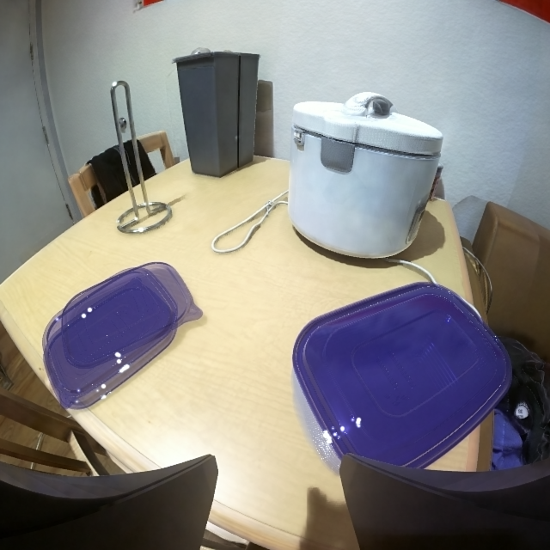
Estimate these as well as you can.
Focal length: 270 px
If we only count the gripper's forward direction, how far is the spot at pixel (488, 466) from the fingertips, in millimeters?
Something like 104 millimeters.
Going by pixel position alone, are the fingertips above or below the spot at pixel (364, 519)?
In the image, the fingertips are above the spot at pixel (364, 519).
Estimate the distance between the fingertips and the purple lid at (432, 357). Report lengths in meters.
0.176 meters away.
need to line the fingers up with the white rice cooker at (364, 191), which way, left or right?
It's right for the white rice cooker at (364, 191).
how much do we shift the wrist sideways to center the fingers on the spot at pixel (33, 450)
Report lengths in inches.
Roughly 14.3 inches left for the spot at pixel (33, 450).
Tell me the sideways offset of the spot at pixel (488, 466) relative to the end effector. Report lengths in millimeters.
317 millimeters right.
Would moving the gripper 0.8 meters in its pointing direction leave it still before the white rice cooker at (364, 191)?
no
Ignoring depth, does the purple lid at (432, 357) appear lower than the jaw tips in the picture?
No.
